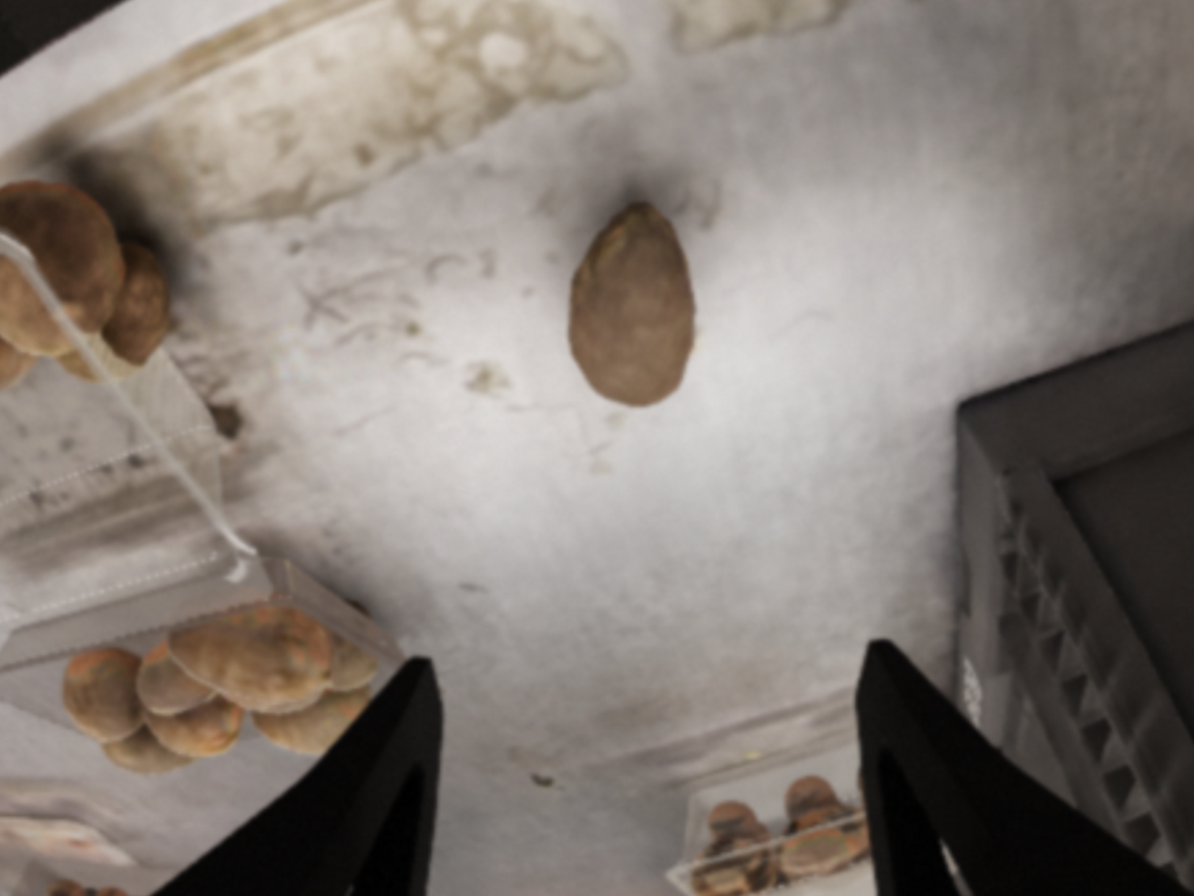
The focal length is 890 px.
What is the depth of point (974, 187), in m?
0.25
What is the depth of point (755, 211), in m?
0.25
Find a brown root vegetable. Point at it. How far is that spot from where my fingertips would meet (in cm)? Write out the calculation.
Where the fingertips would meet: at (649, 679), depth ≈ 12.6 cm
Brown root vegetable: at (632, 296), depth ≈ 21.7 cm
Ahead = object depth - fingertip depth = 21.7 - 12.6 = 9.1 cm
Right of the fingertips ≈ -0.3 cm
Down from the fingertips ≈ -6.4 cm
Total distance = sqrt(ahead^2 + right^2 + down^2) = sqrt(9.1^2 + (-0.3)^2 + (-6.4)^2) = 11.1 cm
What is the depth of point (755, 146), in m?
0.24
